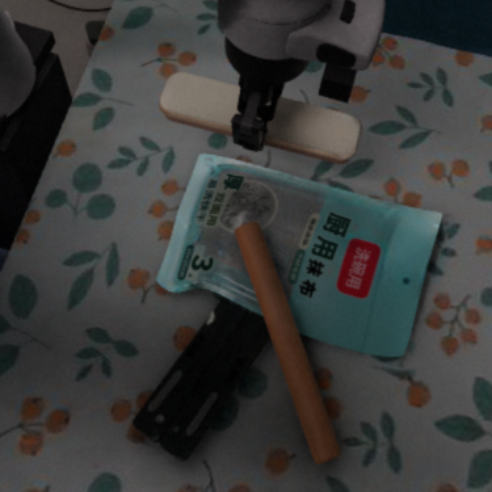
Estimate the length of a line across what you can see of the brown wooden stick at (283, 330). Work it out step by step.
Physical size ≈ 23.6 cm
Endpoints: (245, 224), (329, 460)
Size in the image = √((329 - 245)² + (460 - 224)²) = 251 px
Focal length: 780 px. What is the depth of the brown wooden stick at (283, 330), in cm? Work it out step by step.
Distance from the camera = focal length × physical size / size in the image = 780 × 23.6 / 251 = 73.3 cm
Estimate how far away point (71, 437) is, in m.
0.720
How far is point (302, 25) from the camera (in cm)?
57.8
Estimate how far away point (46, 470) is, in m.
0.704
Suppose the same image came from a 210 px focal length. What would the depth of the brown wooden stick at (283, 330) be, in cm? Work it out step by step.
Distance from the camera = focal length × physical size / size in the image = 210 × 23.6 / 251 = 19.7 cm
